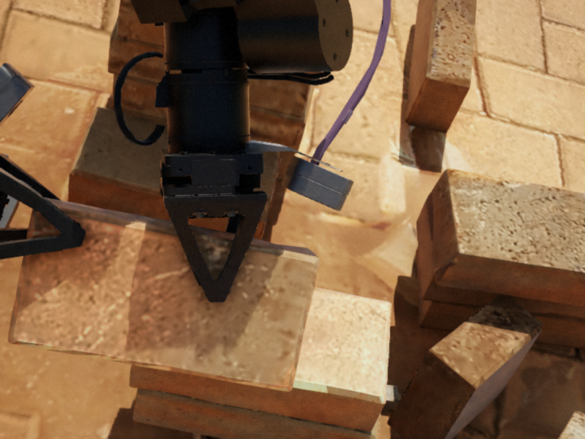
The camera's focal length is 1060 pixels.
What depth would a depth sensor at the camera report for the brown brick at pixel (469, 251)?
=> 915 mm
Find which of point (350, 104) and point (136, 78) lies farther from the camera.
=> Point (136, 78)
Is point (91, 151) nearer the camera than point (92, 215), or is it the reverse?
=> Point (92, 215)
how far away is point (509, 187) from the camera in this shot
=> 977 mm
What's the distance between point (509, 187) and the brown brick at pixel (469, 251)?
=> 97 mm
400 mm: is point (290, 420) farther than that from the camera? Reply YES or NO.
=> YES
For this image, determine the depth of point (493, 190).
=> 968 mm
